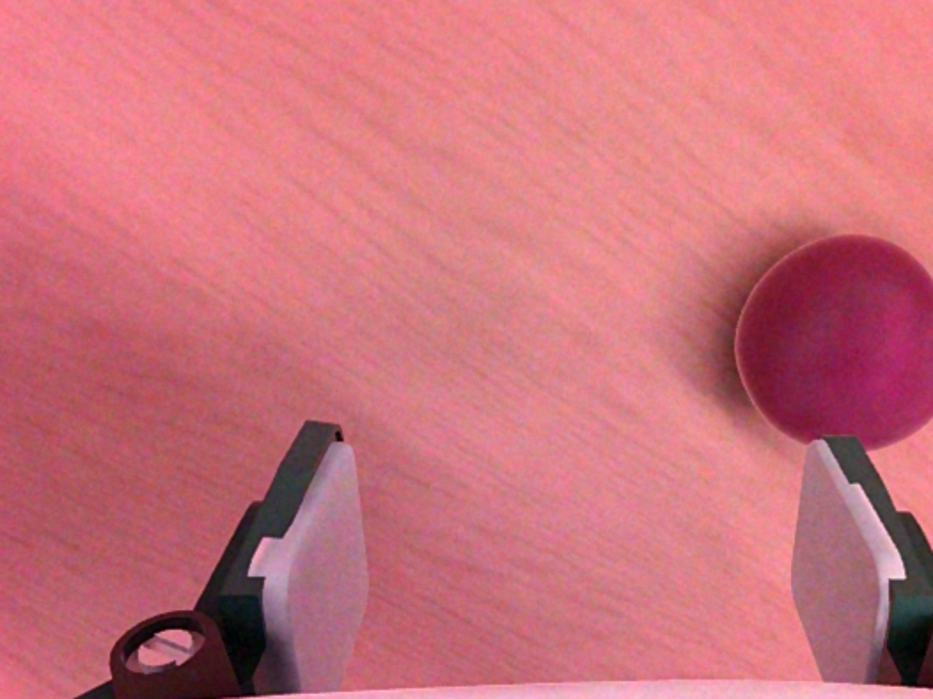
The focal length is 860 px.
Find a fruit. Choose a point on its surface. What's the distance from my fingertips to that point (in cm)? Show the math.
Where the fingertips would meet: pixel (574, 493), depth ≈ 15.8 cm
Fruit: pixel (857, 300), depth ≈ 19.2 cm
Forward = object depth − fingertip depth = 19.2 − 15.8 = 3.4 cm
Right of the fingertips ≈ 6.3 cm
Down from the fingertips ≈ -3.7 cm
Total distance = √(forward² + right² + down²) = √(3.4² + 6.3² + (-3.7)²) = 8.1 cm
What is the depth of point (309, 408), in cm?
25.2
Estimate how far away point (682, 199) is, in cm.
22.9
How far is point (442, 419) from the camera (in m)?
0.253
